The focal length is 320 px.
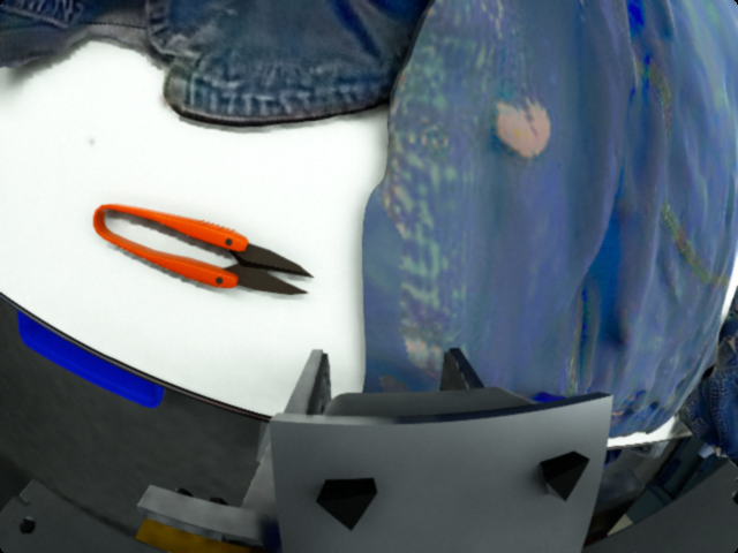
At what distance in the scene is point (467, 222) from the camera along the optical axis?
12.5cm

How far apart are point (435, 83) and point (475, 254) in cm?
7.3

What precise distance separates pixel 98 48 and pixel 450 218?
19.1 cm

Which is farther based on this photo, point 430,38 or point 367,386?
point 367,386

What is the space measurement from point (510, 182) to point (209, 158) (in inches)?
4.97

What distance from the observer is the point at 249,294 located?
5.21 inches

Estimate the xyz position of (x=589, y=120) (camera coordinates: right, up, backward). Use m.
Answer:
(0.110, 0.078, -0.116)

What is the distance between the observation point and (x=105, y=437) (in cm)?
100.0

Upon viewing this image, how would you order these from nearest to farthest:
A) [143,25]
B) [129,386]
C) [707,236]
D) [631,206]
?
[143,25], [631,206], [707,236], [129,386]

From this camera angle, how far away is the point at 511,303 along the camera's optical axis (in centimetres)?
13.3

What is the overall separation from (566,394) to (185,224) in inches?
8.39

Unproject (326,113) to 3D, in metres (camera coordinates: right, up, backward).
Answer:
(-0.017, 0.066, -0.115)

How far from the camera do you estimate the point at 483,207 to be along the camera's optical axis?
0.126 m

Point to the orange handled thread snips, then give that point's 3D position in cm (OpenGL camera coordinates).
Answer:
(246,274), at (-5.1, 0.1, -12.4)

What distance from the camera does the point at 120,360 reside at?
12.7cm

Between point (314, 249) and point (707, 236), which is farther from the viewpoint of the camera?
point (707, 236)

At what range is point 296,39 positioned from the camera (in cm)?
9.8

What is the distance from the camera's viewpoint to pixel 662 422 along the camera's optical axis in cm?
24.0
